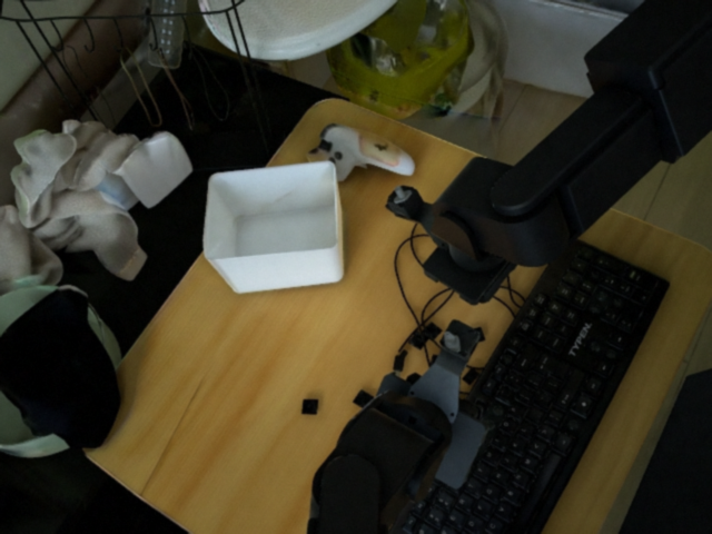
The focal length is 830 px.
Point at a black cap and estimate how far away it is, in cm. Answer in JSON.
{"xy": [77, 381], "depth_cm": 96.6}
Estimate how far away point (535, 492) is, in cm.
84.6
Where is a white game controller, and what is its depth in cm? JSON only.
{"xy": [349, 155], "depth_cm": 105.6}
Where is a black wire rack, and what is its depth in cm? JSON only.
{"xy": [230, 144], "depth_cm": 122.7}
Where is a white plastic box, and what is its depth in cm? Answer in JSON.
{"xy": [263, 226], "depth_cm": 106.8}
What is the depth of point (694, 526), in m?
1.071
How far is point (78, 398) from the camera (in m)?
0.954
